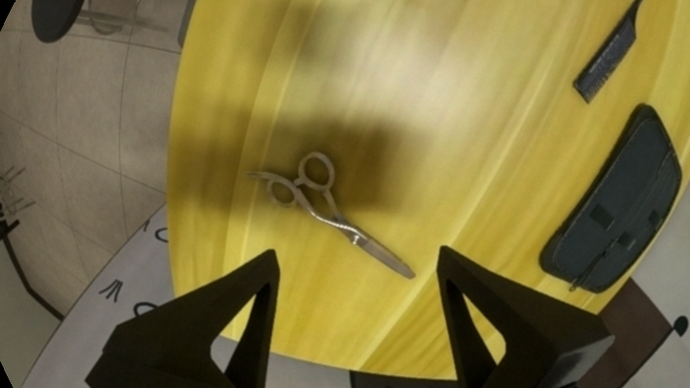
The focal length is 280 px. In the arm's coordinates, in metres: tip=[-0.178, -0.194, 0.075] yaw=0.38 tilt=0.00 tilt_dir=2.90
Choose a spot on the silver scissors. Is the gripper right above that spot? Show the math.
Silver scissors: pixel (393, 265)
Going straight down, the gripper lands at: (358, 171)
Error right in the image: about 0.028 m
Error up in the image: about -0.087 m
Image right, in the arm's axes = (cos(yaw), sin(yaw)) = (cos(0.38), sin(0.38)) = (0.929, 0.371)
Image up, in the arm's axes = (-sin(yaw), cos(yaw)) = (-0.371, 0.929)
Move = error right * image right + error up * image up = 0.028 * (0.929, 0.371) + (-0.087) * (-0.371, 0.929) = (0.058, -0.070) m
Target = tip + move = (-0.178, -0.194) + (0.058, -0.070) = (-0.120, -0.264) m
Length of the move = sqrt(0.058^2 + (-0.070)^2) = 0.091 m
Lined up (within 0.02 m)? 0.091 >= 0.02, so no
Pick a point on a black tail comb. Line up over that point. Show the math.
Black tail comb: pixel (605, 64)
Going straight down, the gripper lands at: (358, 171)
Error right in the image: about 0.208 m
Error up in the image: about 0.102 m
Image right, in the arm's axes = (cos(yaw), sin(yaw)) = (cos(0.38), sin(0.38)) = (0.929, 0.371)
Image up, in the arm's axes = (-sin(yaw), cos(yaw)) = (-0.371, 0.929)
Move = error right * image right + error up * image up = 0.208 * (0.929, 0.371) + 0.102 * (-0.371, 0.929) = (0.155, 0.172) m
Target = tip + move = (-0.178, -0.194) + (0.155, 0.172) = (-0.023, -0.022) m
Length of the move = sqrt(0.155^2 + 0.172^2) = 0.232 m
Lined up to begin with (within 0.02 m)? 0.232 >= 0.02, so no
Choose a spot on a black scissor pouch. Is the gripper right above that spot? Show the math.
Black scissor pouch: pixel (633, 210)
Going straight down, the gripper lands at: (358, 171)
Error right in the image: about 0.313 m
Error up in the image: about -0.042 m
Image right, in the arm's axes = (cos(yaw), sin(yaw)) = (cos(0.38), sin(0.38)) = (0.929, 0.371)
Image up, in the arm's axes = (-sin(yaw), cos(yaw)) = (-0.371, 0.929)
Move = error right * image right + error up * image up = 0.313 * (0.929, 0.371) + (-0.042) * (-0.371, 0.929) = (0.306, 0.077) m
Target = tip + move = (-0.178, -0.194) + (0.306, 0.077) = (0.128, -0.117) m
Length of the move = sqrt(0.306^2 + 0.077^2) = 0.316 m
Lined up (within 0.02 m)? 0.316 >= 0.02, so no
